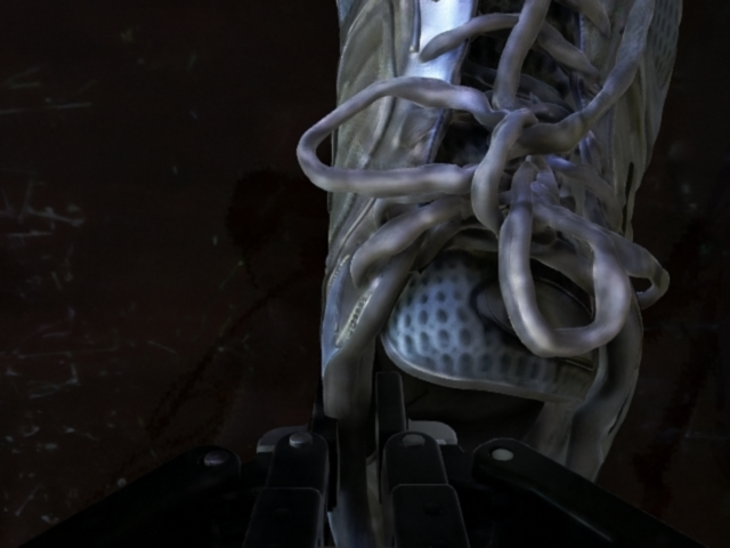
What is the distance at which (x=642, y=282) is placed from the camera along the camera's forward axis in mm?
332

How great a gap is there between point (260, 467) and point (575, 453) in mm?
80

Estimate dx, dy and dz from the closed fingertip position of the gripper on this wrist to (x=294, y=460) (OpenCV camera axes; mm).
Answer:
(-13, 3, -53)

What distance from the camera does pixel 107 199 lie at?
31.8cm

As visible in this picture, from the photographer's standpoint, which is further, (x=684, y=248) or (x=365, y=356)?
(x=684, y=248)

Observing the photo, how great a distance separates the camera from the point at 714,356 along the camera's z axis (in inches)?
13.55

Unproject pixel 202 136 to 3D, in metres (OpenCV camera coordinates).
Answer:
(-0.079, -0.067, 0.310)

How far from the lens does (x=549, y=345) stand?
0.100 meters

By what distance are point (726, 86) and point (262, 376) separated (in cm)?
27.3

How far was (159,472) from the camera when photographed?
0.428ft

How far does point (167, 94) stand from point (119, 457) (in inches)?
7.89

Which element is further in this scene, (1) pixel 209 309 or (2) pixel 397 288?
(1) pixel 209 309

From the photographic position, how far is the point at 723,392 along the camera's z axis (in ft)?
1.149

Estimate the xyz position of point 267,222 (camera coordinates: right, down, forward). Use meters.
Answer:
(-0.049, -0.026, 0.322)

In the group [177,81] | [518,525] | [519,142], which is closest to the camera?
[519,142]

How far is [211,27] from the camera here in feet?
0.971

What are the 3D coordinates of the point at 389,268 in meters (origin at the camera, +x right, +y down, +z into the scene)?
(0.005, -0.001, 0.121)

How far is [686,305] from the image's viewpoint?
336mm

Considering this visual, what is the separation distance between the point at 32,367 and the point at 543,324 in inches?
12.63

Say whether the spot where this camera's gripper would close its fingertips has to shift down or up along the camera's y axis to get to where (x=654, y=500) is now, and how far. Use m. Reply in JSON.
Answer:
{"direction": "down", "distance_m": 0.095}

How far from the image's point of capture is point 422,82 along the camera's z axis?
0.408ft

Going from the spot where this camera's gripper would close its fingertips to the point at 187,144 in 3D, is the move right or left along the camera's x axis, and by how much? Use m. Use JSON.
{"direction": "left", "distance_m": 0.084}

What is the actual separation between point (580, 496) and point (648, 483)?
284mm

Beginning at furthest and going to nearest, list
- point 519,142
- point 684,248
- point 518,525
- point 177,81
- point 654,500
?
point 654,500, point 684,248, point 177,81, point 518,525, point 519,142

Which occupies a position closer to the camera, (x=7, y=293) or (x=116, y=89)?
(x=116, y=89)

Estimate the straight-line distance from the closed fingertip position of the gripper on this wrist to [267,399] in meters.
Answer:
0.172

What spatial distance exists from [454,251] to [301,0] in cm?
21.2
